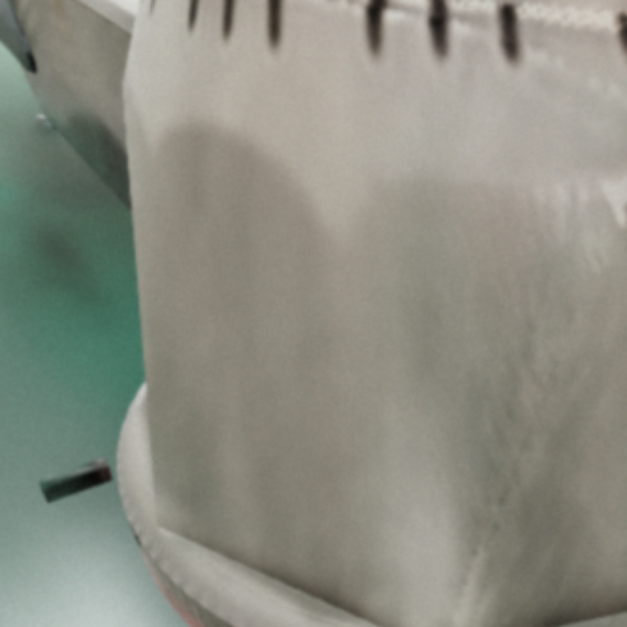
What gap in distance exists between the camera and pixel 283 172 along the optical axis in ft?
0.394

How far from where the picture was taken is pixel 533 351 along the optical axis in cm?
11.5

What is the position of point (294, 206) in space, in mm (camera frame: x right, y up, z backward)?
(-2, 14, -121)

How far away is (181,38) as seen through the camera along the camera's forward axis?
133mm

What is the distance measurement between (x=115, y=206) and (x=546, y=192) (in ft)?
0.998

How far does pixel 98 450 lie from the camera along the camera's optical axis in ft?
0.772

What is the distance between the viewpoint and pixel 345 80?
0.375 feet

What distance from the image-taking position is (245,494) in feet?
0.483

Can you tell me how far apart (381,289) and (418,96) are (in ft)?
0.080

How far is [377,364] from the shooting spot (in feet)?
0.398

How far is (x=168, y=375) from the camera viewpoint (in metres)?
0.150

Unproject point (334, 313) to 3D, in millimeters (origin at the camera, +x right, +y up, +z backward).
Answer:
(3, 0, -123)
